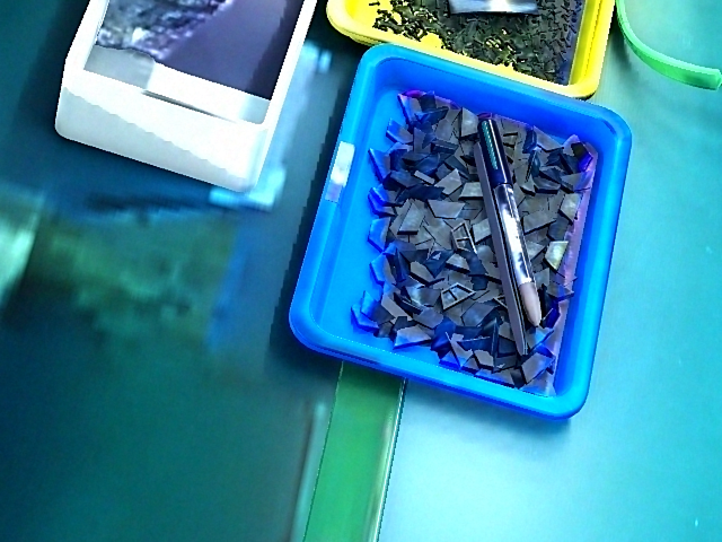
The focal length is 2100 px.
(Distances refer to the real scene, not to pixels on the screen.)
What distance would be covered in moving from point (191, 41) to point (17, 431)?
29.3 centimetres

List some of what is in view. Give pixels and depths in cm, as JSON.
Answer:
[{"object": "blue tray", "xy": [327, 296], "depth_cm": 124.0}, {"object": "white box", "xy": [120, 117], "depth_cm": 124.2}, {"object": "flat green cable", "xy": [706, 79], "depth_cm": 133.4}, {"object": "thin dark strip", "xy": [512, 307], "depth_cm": 124.4}, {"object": "yellow tray", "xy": [595, 31], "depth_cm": 136.6}]

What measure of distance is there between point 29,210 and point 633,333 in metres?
0.37

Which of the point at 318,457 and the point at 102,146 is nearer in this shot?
the point at 318,457

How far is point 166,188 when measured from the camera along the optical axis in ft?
4.16

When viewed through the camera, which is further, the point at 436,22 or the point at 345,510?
the point at 436,22

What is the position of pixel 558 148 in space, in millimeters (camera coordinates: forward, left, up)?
(1328, -125, 77)

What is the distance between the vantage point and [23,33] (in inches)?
51.51

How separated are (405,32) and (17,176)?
10.84 inches

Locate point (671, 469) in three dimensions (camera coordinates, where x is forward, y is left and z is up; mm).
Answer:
(1227, -182, -116)

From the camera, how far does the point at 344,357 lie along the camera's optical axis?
1.19 meters

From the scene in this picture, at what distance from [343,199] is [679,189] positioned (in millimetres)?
230

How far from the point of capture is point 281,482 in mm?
1175

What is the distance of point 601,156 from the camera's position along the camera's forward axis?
1331 mm

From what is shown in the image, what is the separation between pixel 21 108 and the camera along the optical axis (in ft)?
4.19

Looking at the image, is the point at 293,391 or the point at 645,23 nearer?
the point at 293,391

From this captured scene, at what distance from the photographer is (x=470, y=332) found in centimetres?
123.6

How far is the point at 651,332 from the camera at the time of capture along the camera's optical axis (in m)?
1.28
